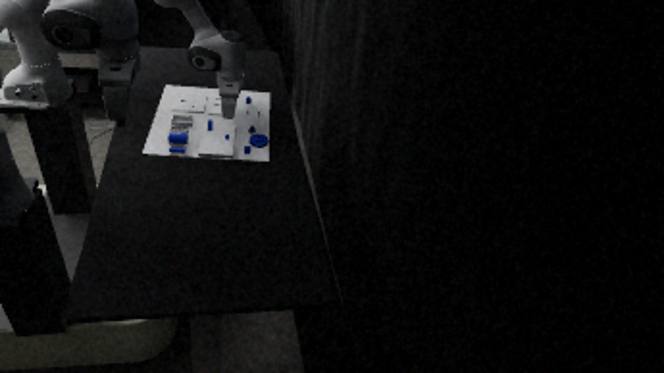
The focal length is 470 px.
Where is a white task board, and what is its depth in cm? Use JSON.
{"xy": [179, 108], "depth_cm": 160.2}
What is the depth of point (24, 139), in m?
2.59
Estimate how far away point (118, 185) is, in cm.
131.4
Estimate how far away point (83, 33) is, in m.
0.90
